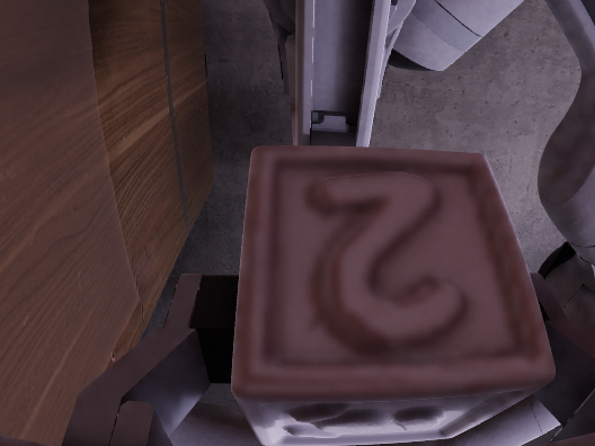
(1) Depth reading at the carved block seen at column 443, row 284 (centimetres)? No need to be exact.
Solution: Estimated at 7 centimeters.
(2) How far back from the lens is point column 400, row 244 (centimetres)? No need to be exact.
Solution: 7 centimeters or so.
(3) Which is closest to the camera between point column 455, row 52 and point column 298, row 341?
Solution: Point column 298, row 341, by the look of it.
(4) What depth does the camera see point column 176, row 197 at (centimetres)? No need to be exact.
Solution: Looks like 61 centimeters.
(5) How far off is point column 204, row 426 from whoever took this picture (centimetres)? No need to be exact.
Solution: 50 centimeters, roughly.
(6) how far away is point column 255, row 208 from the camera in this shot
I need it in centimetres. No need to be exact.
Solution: Depth: 7 centimeters.
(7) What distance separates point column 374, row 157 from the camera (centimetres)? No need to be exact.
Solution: Estimated at 8 centimeters.
